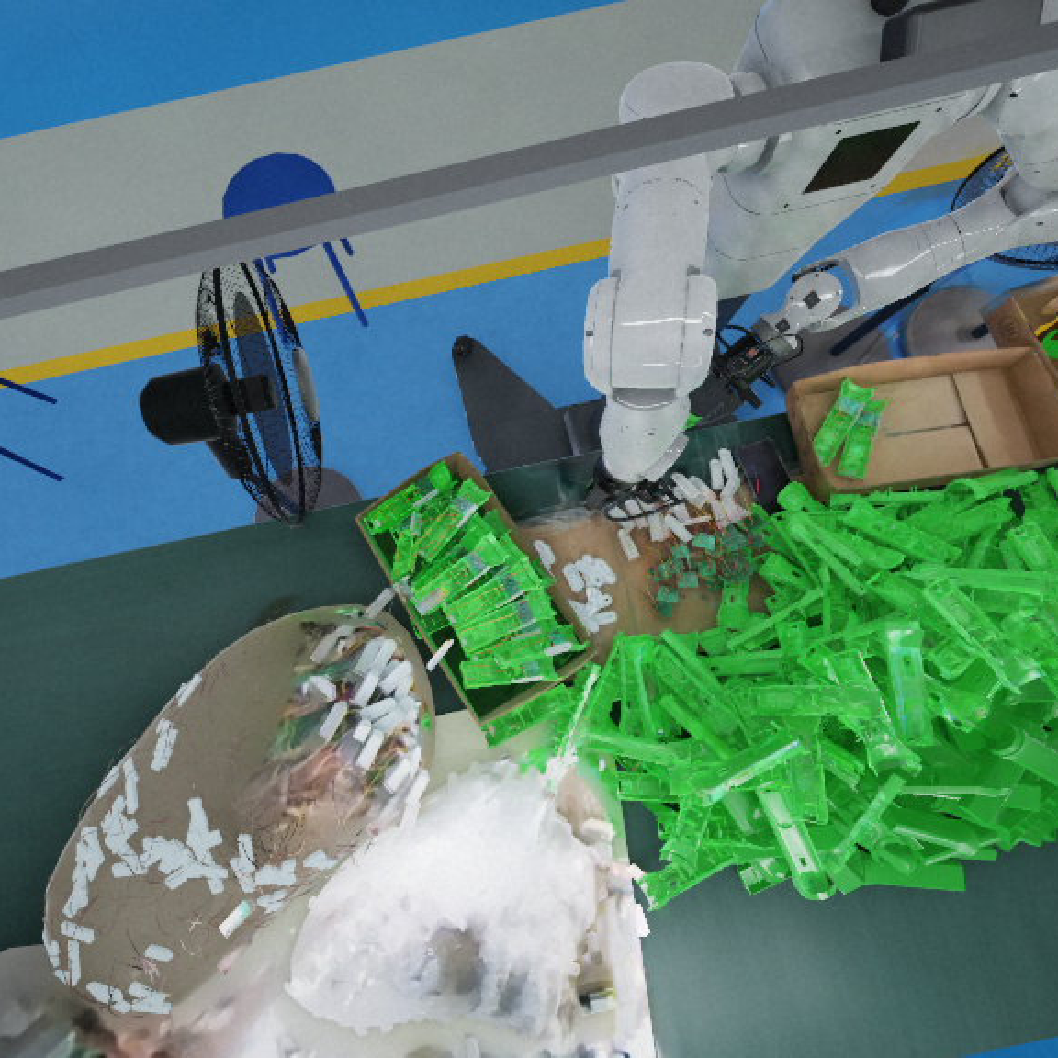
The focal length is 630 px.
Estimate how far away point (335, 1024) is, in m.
1.012
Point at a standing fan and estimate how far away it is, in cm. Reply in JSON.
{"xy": [190, 406], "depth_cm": 100.0}
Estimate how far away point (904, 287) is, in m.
0.968
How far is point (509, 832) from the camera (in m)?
1.006
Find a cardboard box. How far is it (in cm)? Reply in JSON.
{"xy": [965, 438], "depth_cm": 114.8}
